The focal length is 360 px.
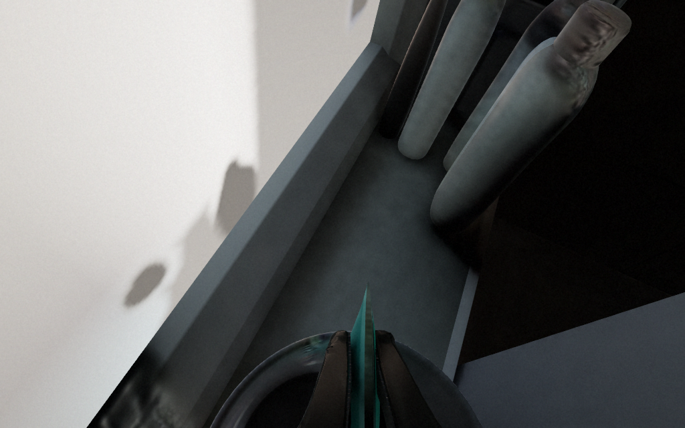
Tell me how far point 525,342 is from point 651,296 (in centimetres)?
38.6

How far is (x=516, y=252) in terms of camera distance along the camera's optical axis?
0.924m

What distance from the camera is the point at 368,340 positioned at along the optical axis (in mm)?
87

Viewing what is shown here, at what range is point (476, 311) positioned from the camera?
99.9 centimetres

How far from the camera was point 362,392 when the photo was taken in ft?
0.272

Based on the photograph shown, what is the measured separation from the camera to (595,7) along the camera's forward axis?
0.199m

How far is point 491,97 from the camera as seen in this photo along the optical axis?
1.016ft

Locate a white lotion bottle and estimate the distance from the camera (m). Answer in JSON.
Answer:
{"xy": [461, 58], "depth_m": 0.285}

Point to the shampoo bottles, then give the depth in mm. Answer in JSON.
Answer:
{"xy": [546, 99], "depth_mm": 215}

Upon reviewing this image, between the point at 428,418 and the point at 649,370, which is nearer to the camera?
the point at 428,418

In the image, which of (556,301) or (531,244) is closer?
(531,244)

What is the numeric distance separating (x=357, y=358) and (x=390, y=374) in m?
0.012

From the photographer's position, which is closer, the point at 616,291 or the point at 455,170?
the point at 455,170

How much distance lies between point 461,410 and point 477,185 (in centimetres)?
17.9

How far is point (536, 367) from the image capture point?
20.5cm

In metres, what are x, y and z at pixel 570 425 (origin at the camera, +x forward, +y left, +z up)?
(0.162, -0.103, -0.096)

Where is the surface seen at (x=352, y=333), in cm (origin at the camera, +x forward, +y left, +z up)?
(10.7, -0.3, -3.6)

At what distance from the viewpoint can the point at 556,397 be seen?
177mm

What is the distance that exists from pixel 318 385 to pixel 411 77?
1.029 ft
